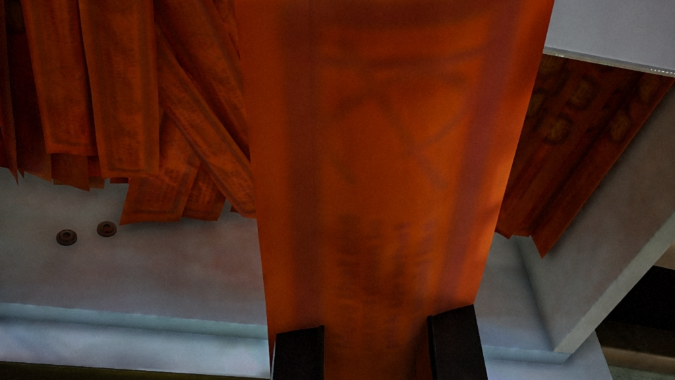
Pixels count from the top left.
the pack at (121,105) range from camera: 308 mm
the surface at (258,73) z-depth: 64 mm
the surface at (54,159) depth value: 352 mm
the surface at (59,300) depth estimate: 340 mm
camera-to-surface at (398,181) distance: 73 mm
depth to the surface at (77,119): 318 mm
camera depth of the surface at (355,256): 82 mm
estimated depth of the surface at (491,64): 66 mm
